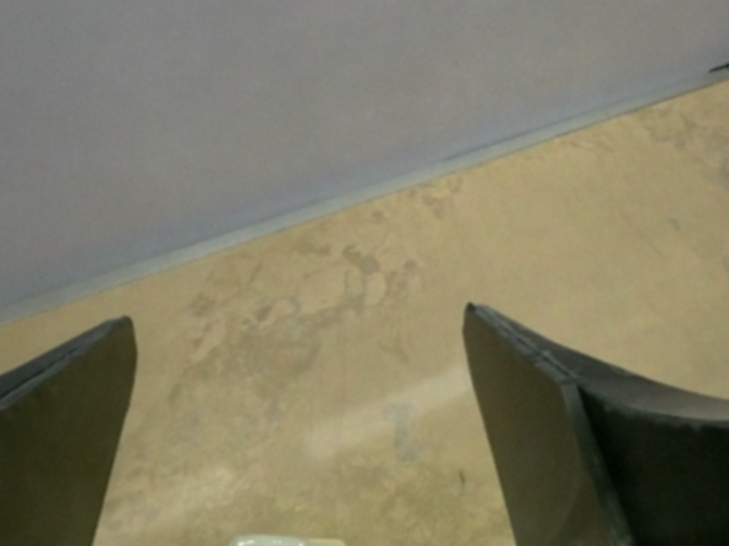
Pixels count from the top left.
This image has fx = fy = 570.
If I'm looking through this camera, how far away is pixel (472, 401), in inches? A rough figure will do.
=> ~22 inches
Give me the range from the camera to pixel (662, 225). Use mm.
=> ~688 millimetres
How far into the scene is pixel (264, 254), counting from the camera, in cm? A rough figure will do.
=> ~63 centimetres
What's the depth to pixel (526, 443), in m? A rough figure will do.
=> ~0.11 metres
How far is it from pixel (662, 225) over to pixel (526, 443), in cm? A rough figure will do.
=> ~67 centimetres
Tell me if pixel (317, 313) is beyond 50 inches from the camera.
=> no
